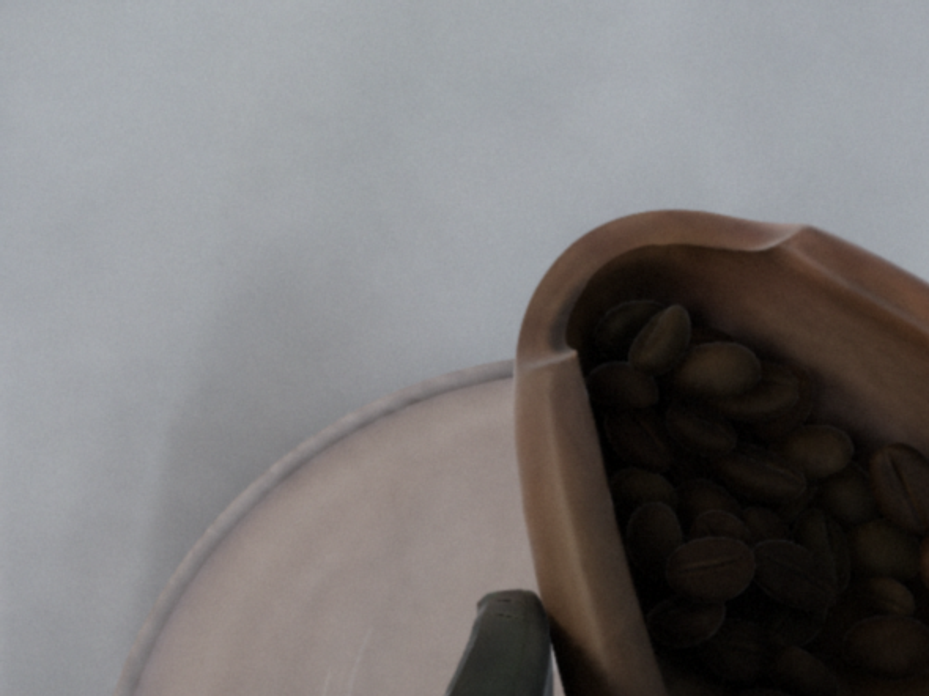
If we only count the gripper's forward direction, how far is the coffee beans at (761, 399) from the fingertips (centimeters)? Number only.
2
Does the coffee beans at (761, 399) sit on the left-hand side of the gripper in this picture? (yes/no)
yes
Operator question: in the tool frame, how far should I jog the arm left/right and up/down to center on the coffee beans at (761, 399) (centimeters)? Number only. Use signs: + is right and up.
[-1, 2]
